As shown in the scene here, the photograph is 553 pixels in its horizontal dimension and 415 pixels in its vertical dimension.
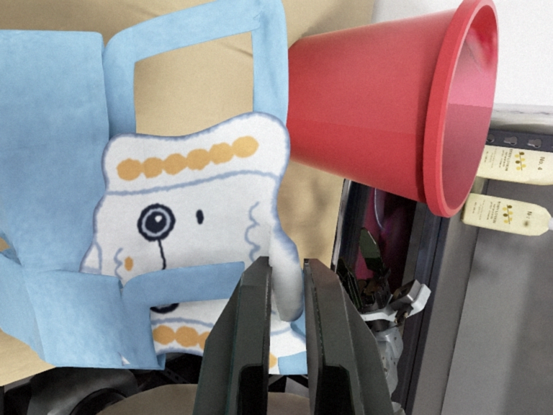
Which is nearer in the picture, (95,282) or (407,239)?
(95,282)

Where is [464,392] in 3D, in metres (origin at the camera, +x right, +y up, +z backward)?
(0.570, -0.559, -1.291)

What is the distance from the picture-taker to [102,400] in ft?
1.69

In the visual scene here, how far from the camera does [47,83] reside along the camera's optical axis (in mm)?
187

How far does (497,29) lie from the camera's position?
2.187ft

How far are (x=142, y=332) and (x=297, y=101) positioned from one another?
1.778ft

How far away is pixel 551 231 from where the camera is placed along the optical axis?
45.97 inches

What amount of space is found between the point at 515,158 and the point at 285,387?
1.16 metres

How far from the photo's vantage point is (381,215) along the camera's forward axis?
107.0 centimetres

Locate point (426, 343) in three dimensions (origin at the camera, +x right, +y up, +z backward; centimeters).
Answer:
(32.0, -28.9, -90.8)

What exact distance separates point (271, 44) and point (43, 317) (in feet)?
0.54

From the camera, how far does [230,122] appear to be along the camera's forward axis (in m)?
0.18

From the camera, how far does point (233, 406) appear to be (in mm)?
86

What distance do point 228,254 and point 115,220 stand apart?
0.187 feet

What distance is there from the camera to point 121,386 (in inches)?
21.94

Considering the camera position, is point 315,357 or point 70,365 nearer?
point 315,357

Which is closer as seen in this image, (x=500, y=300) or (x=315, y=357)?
(x=315, y=357)
